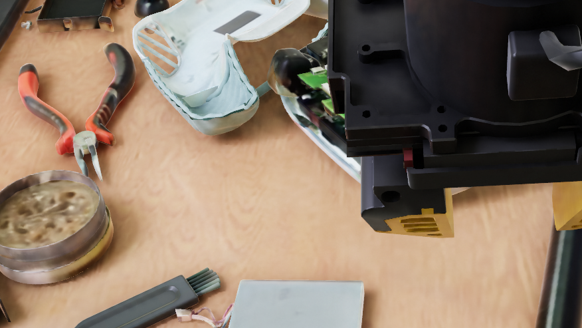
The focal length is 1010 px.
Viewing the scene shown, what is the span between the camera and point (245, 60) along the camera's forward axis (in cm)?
64.1

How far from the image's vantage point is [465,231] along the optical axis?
49.9cm

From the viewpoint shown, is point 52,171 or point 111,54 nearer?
point 52,171

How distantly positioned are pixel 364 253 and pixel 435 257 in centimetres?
3.5

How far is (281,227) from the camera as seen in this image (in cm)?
51.7

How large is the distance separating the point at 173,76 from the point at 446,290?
24.5 cm

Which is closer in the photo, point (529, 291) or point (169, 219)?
point (529, 291)

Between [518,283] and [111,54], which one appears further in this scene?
[111,54]

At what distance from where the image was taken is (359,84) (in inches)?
11.07

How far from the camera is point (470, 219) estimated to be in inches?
19.91

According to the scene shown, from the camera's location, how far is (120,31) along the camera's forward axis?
0.687 meters

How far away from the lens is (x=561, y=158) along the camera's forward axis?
268 millimetres

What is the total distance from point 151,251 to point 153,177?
0.060 metres

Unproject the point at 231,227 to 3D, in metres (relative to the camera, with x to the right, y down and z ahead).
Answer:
(-0.031, 0.033, 0.521)

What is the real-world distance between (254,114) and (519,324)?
0.217 metres

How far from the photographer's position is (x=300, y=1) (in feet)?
2.043

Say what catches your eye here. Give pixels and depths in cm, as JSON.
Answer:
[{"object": "white controller back shell", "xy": [218, 14], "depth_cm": 65.7}, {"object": "grey battery pack", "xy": [313, 313], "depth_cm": 45.7}, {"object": "black battery tray", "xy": [71, 2], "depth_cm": 72.2}]

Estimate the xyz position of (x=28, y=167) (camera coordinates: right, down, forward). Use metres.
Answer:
(-0.151, 0.002, 0.580)
